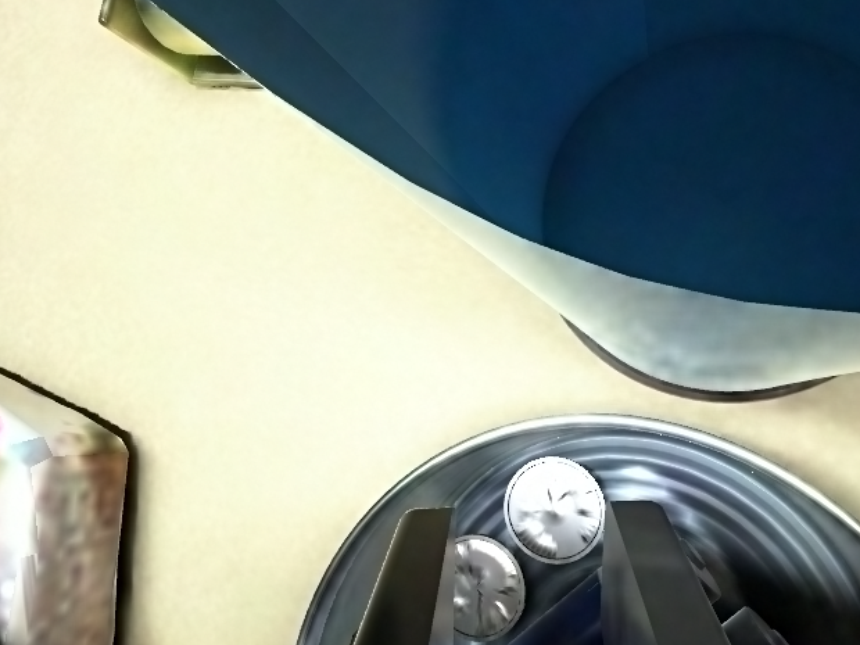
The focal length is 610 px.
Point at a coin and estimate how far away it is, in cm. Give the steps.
Position in the image: (545, 504)
Edges: (517, 472), (592, 547)
Apparent size = √((592 − 517)² + (547 − 472)²) = 106 px
Physical size ≈ 1.8 cm
Distance from the camera = focal length × physical size / apparent size = 610 × 1.8 / 106 = 10.4 cm
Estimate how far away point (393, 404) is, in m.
0.12
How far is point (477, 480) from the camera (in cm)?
11.5
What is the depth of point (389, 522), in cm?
9.1
